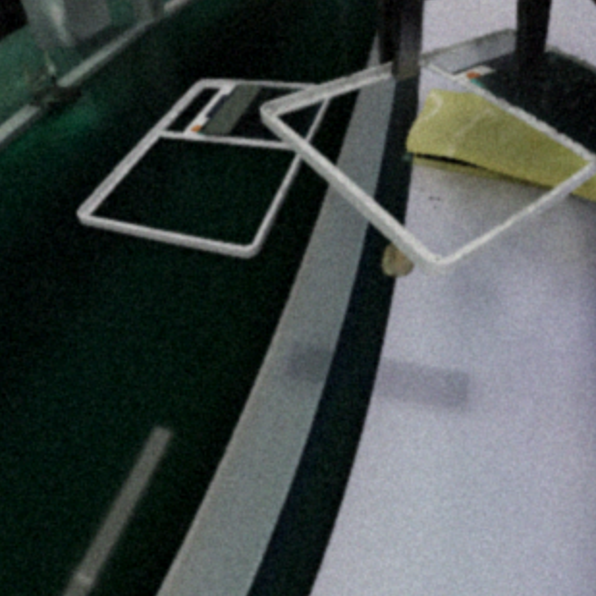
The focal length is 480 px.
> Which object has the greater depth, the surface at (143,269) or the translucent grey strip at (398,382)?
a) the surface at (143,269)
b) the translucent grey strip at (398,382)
a
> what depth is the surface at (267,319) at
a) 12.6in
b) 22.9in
a
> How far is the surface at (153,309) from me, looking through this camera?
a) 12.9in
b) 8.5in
a
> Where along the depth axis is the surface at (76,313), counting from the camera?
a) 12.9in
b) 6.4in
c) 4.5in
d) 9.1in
a
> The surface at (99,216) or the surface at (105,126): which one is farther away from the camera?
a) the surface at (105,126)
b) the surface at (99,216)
a
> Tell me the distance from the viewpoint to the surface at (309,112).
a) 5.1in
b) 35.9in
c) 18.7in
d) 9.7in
c
